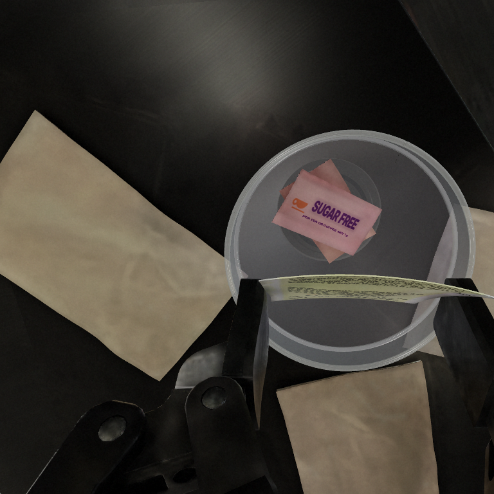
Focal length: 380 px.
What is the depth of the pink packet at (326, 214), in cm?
23.3
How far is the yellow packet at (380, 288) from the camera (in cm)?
9.7
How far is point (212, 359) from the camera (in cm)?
9.4
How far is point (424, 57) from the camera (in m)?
0.224
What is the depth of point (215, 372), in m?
0.091
